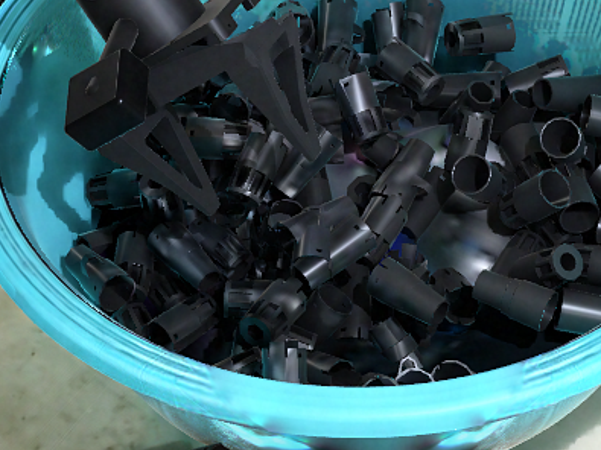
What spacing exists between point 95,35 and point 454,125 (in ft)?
0.739

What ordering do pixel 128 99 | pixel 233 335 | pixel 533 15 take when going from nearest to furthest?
pixel 128 99, pixel 233 335, pixel 533 15

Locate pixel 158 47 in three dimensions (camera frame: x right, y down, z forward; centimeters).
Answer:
(-7.7, -9.7, 169.5)

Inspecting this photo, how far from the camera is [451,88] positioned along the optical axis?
6.269 ft

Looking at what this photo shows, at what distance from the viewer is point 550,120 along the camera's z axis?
1825 mm

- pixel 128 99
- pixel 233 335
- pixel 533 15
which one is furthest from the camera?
pixel 533 15

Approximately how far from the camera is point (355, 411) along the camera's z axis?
161.9 cm

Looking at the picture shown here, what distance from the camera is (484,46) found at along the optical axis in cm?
189.7

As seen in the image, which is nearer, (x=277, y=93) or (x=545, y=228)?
(x=277, y=93)

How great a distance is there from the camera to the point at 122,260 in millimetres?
1817

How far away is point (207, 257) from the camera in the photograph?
5.932 feet

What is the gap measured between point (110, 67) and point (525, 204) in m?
0.291

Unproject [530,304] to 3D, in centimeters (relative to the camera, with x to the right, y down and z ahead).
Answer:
(12.9, 4.5, 174.7)

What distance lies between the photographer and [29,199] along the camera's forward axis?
179.6 centimetres

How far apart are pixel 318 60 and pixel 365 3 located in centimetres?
6.6

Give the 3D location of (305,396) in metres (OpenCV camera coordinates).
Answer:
(0.002, 0.090, 1.627)

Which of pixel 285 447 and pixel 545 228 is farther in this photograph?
pixel 545 228

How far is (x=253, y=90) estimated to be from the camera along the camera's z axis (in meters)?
1.686

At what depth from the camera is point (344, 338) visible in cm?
179.3

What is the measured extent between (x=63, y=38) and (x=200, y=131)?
11.4cm

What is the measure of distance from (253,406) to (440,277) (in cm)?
22.1

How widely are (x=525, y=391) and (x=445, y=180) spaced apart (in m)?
0.254

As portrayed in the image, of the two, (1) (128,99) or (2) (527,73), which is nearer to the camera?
(1) (128,99)
